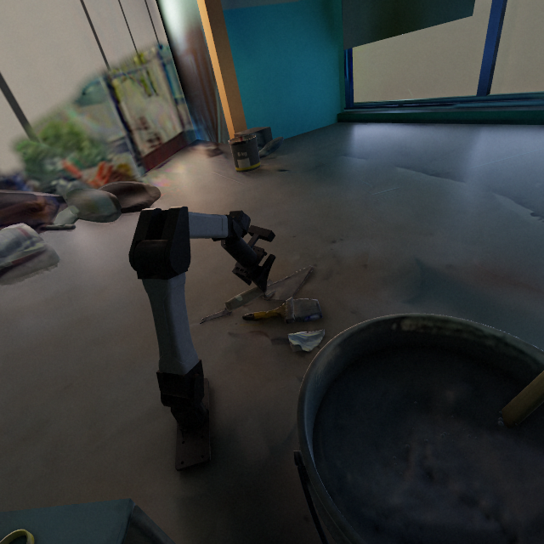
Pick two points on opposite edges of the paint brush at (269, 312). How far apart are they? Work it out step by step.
True size ≈ 24.0 cm
Edge pixels: (242, 316), (320, 306)
Size in the image = √((320 - 242)² + (316 - 306)²) = 79 px
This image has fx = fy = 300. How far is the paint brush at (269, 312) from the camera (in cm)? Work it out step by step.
Depth = focal length × true size / size in the image = 300 × 24.0 / 79 = 91.1 cm
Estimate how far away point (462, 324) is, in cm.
38.5
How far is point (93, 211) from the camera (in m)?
2.107
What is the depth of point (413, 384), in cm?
38.0
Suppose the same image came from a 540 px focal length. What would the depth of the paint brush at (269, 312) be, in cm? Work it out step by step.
Depth = focal length × true size / size in the image = 540 × 24.0 / 79 = 164.1 cm
